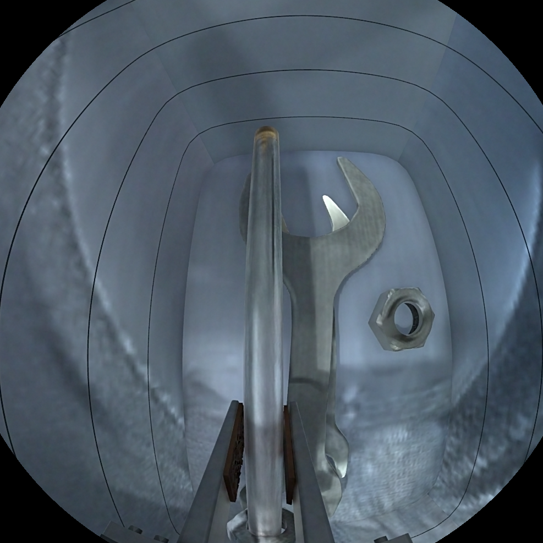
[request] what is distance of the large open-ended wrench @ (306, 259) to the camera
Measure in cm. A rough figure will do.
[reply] 17 cm.
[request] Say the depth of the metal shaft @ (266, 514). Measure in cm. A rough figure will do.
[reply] 6 cm.
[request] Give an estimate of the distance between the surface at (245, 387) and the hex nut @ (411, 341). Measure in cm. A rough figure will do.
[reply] 12 cm.
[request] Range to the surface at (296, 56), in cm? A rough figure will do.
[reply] 12 cm.
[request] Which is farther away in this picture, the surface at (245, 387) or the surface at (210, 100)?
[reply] The surface at (210, 100).
